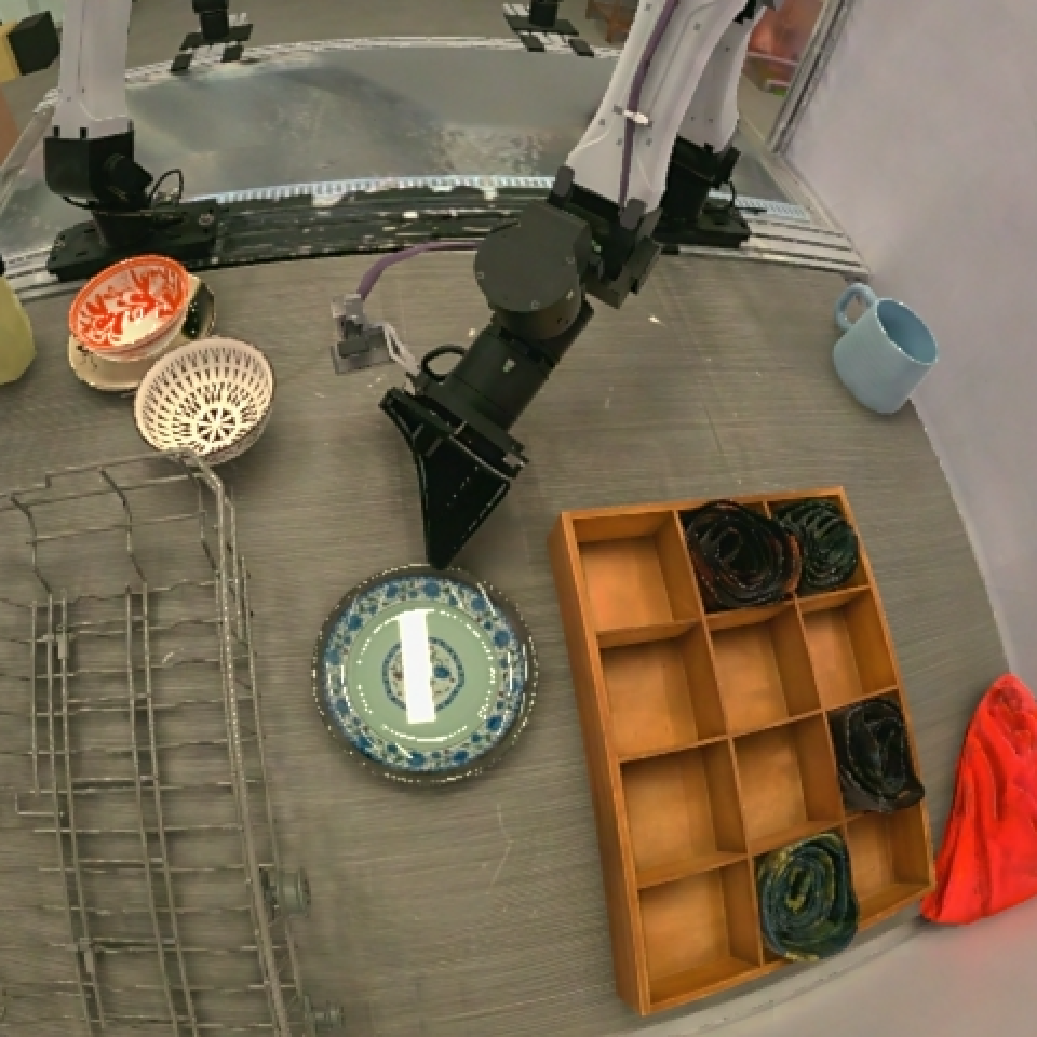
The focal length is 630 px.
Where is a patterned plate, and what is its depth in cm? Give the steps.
Location: (409, 649)
Endpoints: (345, 594), (505, 753)
Apparent span = sqrt((505 - 345)**2 + (753 - 594)**2) = 226 px
Actual span ~ 15.3 cm
Depth = focal length * actual span / apparent span = 630 * 15.3 / 226 = 42.7 cm
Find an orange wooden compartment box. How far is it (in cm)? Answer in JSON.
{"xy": [742, 774], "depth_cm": 39.6}
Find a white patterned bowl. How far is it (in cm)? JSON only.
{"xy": [223, 415], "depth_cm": 49.7}
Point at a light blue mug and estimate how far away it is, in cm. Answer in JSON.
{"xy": [893, 353], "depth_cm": 49.0}
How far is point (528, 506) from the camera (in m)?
0.487
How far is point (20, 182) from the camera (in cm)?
67.3
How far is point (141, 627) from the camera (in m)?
0.431
